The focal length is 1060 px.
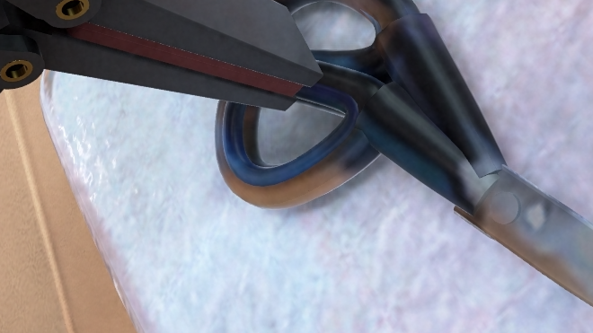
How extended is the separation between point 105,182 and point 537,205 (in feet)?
0.569

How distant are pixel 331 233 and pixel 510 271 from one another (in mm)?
58

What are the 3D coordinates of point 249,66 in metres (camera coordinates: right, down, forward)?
(-0.010, -0.022, 0.235)

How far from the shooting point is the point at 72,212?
0.518m

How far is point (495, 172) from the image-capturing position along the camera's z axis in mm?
261

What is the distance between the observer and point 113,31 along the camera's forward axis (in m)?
0.207

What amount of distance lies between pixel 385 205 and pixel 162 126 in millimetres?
100

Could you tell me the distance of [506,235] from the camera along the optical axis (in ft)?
0.850

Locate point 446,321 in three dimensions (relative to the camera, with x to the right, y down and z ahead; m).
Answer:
(0.038, 0.040, 0.269)

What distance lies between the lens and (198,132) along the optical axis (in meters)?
0.342

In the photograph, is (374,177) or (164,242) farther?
(164,242)

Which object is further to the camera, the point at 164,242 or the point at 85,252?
the point at 85,252

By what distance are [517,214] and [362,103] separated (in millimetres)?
50

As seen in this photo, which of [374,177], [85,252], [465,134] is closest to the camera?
[465,134]

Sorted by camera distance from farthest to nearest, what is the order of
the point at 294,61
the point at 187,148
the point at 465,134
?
the point at 187,148 → the point at 465,134 → the point at 294,61

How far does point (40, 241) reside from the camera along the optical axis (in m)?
0.532

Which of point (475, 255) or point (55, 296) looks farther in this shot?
point (55, 296)

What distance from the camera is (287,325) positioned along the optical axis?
12.02 inches

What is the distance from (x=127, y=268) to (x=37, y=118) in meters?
0.212

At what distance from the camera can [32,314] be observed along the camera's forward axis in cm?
52.8

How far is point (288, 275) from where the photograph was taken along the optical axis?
0.307 meters

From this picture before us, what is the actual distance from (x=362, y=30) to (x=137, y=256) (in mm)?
114

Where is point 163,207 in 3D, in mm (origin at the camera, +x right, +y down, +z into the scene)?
(-44, 14, 349)
